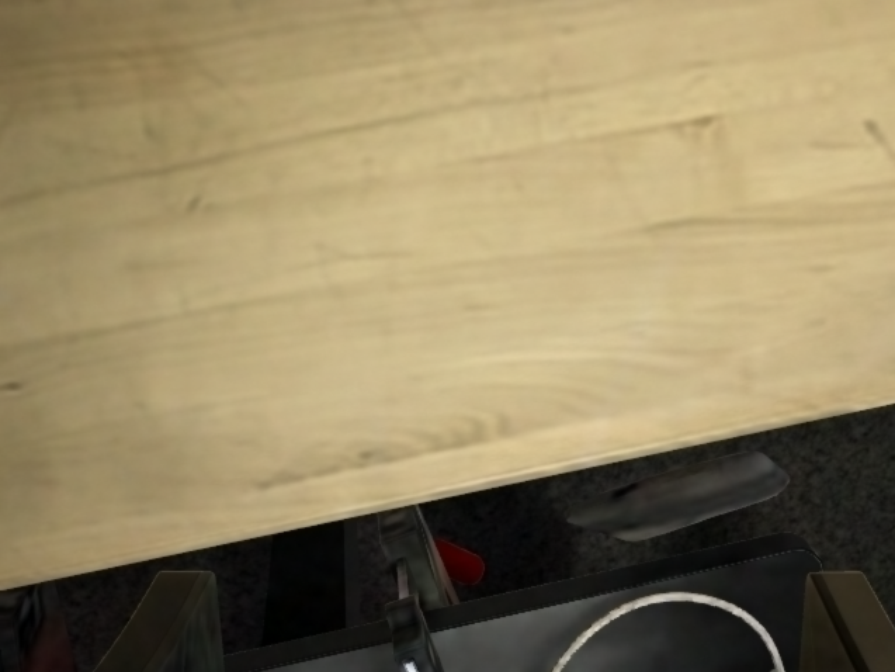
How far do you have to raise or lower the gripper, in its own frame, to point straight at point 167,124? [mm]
The up/down move of the end effector in its own frame that lines it up with point 167,124 is 43 mm up.
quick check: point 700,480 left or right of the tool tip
Point 700,480? right.
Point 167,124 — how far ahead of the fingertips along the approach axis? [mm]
Point 167,124 is 296 mm ahead.
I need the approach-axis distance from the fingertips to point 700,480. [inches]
Close to 14.2 in.
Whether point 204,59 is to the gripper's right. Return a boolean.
False
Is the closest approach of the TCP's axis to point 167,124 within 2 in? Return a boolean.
False
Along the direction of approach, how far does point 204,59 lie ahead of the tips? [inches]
11.7 in forward.
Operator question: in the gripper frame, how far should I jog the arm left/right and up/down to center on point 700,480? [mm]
It's 81 mm right and 131 mm down in the gripper's frame.
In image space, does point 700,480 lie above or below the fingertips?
Point 700,480 appears above the fingertips in the image.
